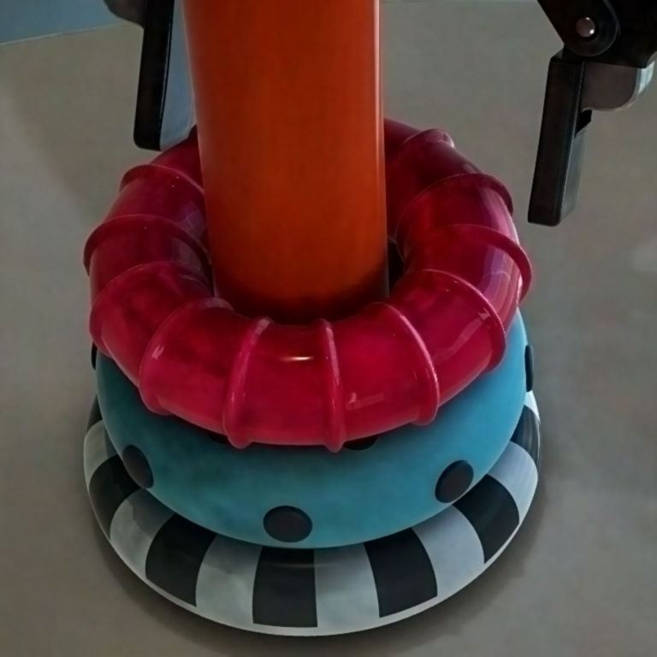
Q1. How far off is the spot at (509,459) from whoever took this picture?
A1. 532 millimetres

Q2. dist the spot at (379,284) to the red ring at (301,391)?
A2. 39 millimetres

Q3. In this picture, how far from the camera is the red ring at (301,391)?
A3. 477 millimetres

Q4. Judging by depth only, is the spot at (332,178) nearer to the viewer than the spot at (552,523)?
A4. yes

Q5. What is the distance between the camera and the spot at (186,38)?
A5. 462 millimetres

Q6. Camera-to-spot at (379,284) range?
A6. 505 millimetres

